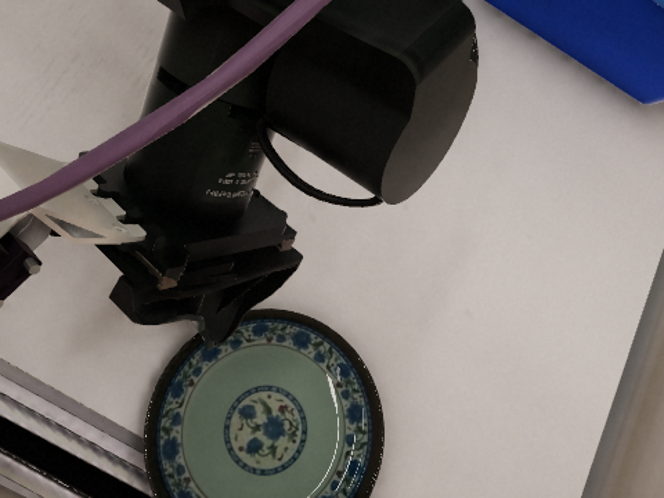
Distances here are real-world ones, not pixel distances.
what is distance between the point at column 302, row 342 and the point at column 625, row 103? 37.8 cm
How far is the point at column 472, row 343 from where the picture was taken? 48.4 cm
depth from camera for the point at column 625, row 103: 59.2 cm
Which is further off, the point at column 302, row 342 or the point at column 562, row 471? the point at column 562, row 471
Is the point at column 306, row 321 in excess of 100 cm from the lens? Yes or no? no
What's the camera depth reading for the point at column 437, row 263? 48.7 cm
